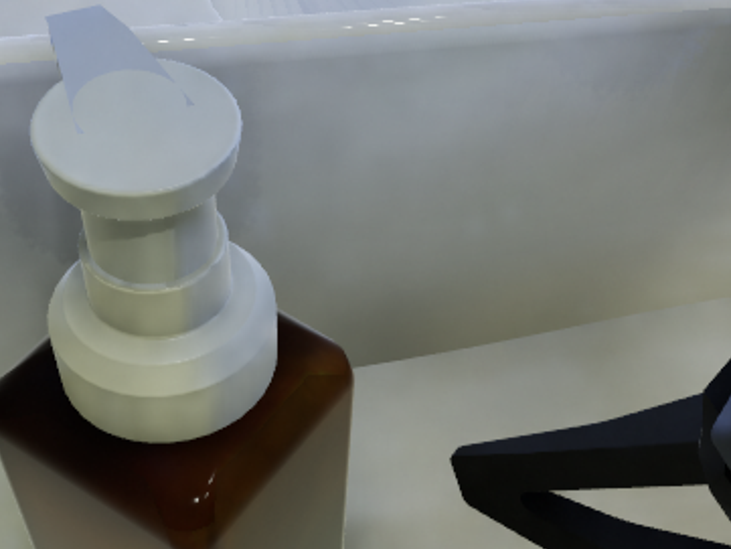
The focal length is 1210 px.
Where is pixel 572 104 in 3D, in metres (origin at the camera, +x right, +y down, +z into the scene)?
(0.053, -0.043, 0.305)

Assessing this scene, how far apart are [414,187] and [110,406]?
4.58 inches

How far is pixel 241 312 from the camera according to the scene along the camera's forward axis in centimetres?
23.1

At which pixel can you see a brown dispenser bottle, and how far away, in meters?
(252, 513), 0.246 meters

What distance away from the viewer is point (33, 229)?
0.299 meters

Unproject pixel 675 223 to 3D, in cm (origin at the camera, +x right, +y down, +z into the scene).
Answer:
(9.5, -1.5, 36.3)

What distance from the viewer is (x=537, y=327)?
390 millimetres

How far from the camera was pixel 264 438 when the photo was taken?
243mm

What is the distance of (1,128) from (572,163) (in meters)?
0.143

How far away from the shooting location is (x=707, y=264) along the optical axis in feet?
1.270

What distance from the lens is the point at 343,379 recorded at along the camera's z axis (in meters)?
0.258

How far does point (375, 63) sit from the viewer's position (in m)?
0.279

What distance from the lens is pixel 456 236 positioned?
0.338 m
